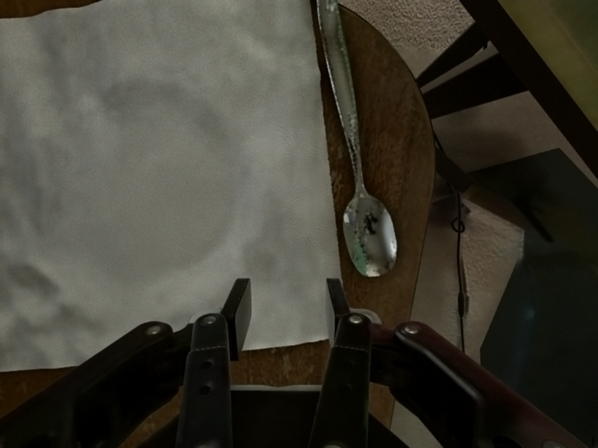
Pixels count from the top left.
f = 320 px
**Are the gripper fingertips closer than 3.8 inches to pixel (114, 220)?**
No

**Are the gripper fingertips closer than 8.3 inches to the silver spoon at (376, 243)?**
Yes

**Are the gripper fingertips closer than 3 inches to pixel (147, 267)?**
No

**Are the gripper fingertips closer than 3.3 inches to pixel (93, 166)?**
No

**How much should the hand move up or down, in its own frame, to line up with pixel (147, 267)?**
Down: 1.1 inches

